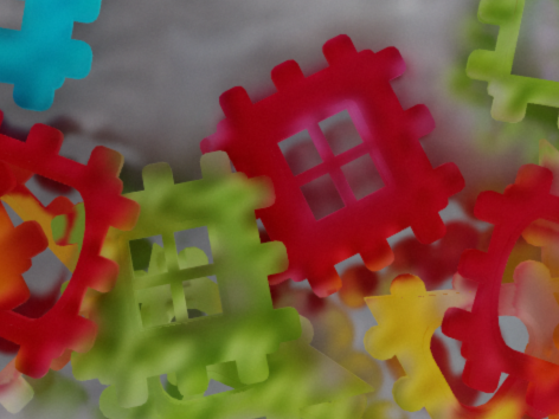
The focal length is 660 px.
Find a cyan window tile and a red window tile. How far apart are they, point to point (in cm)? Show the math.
Cyan window tile: pixel (40, 72), depth ≈ 15.8 cm
Red window tile: pixel (368, 90), depth ≈ 16.0 cm
Gap across the image ≈ 7.9 cm
Depth gap = 16.0 - 15.8 = 0.2 cm
Distance = √(gap across the image² + depth gap²) = √(7.9² + 0.2²) = 7.9 cm
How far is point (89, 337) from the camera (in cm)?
14.7
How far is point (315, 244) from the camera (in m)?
0.159
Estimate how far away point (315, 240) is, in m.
0.159
